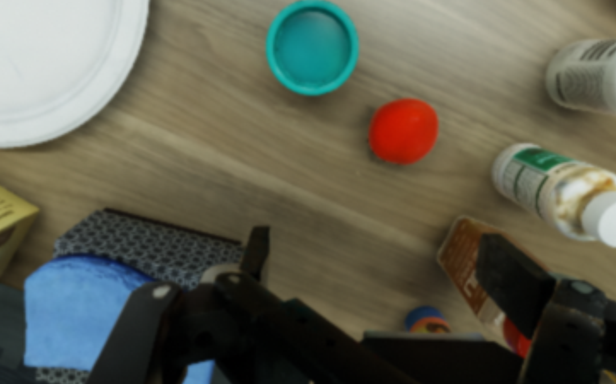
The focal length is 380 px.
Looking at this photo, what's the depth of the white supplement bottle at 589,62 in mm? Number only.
221
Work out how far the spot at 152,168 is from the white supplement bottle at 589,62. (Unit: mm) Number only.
293
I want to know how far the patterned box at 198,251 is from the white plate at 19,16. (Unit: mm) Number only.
195
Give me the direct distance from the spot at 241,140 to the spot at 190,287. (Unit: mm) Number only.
104
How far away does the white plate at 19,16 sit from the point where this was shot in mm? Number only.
235
